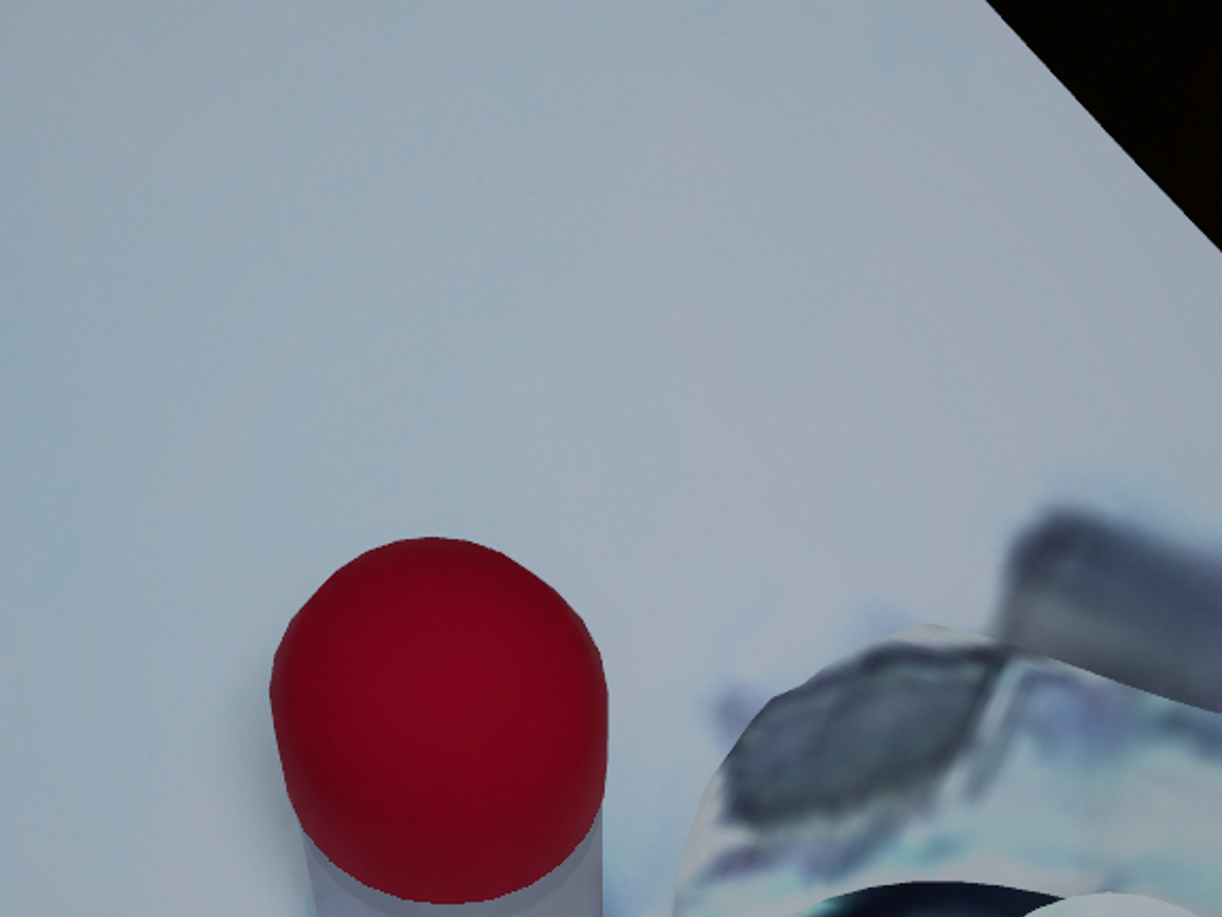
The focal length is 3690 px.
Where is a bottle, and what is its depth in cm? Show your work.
Location: (438, 890)
Edges: (284, 777), (606, 777)
Apparent size = 606 − 284 = 322 px
True size ≈ 3.4 cm
Depth = focal length × true size ÷ apparent size = 3690 × 3.4 ÷ 322 = 39.0 cm
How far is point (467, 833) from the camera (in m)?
0.380
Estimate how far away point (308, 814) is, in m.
0.393
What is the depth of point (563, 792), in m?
0.383
